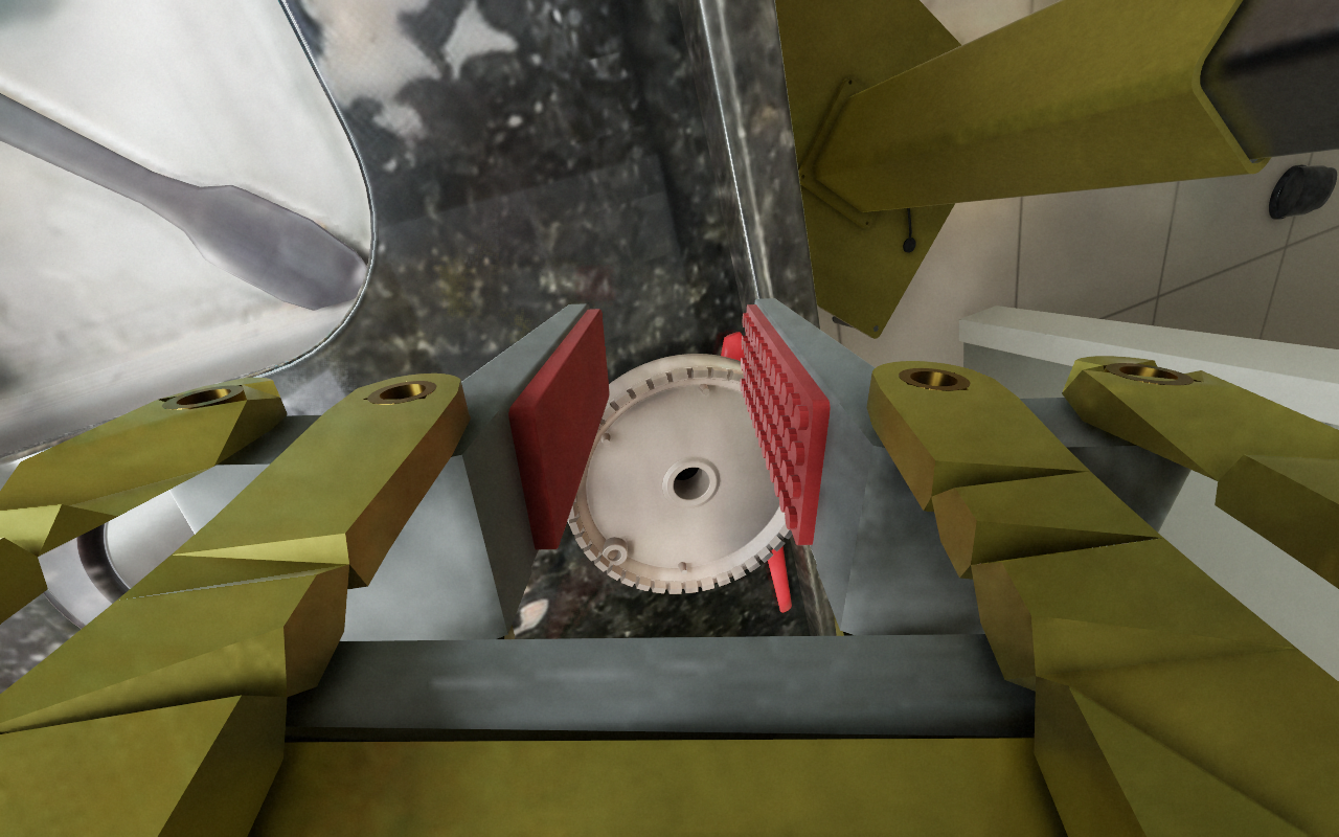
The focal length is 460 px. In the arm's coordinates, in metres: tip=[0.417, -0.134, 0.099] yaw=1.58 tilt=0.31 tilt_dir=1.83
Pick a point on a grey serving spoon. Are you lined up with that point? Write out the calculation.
Grey serving spoon: pixel (243, 242)
Where the gripper would land: (610, 307)
Gap right in the image: about -0.169 m
Gap up in the image: about 0.031 m
Image right, in the arm's axes = (cos(yaw), sin(yaw)) = (cos(1.58), sin(1.58)) = (-0.009, 1.000)
Image up, in the arm's axes = (-sin(yaw), cos(yaw)) = (-1.000, -0.009)
Move = gap right * image right + gap up * image up = -0.169 * (-0.009, 1.000) + 0.031 * (-1.000, -0.009) = (-0.029, -0.169) m
Target = tip + move = (0.417, -0.134) + (-0.029, -0.169) = (0.388, -0.303) m
Distance to move = sqrt((-0.029)^2 + (-0.169)^2) = 0.171 m
Lined up (within 0.02 m)? 0.171 >= 0.02, so no
